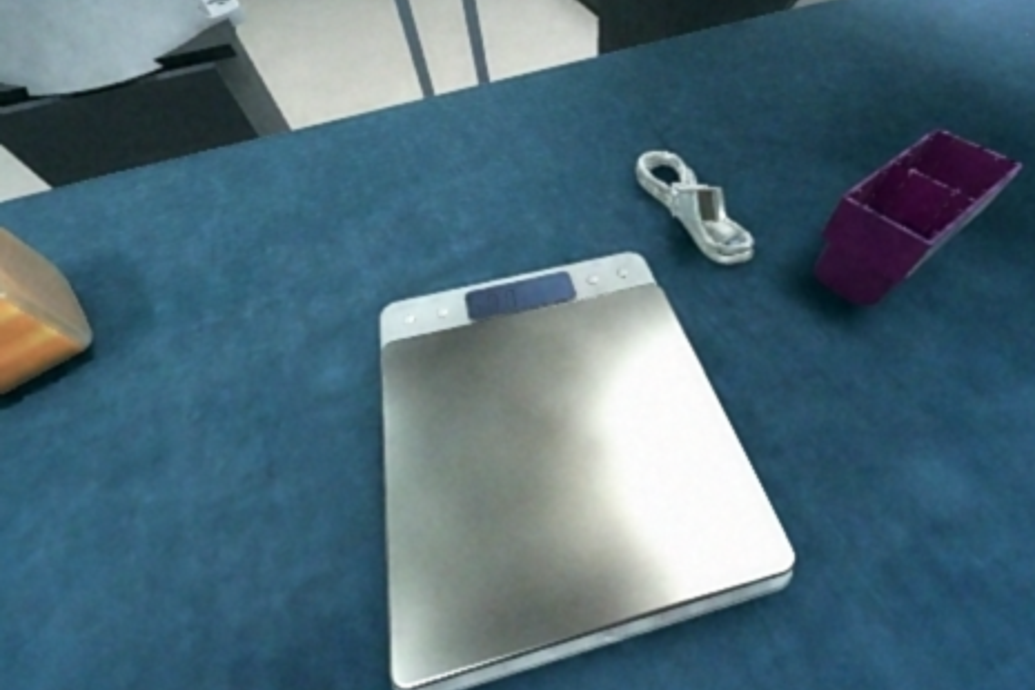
will need to grip the purple holder, how wide is it
In centimetres, please.
3.4 centimetres.
Check whether the width of the digital scale is under 4.2 centimetres. Reply YES or NO.
NO.
The white coiled usb cable at pixel [706, 212] is how far from the purple holder at pixel [891, 203]? In centimetres, please.
6.9 centimetres.
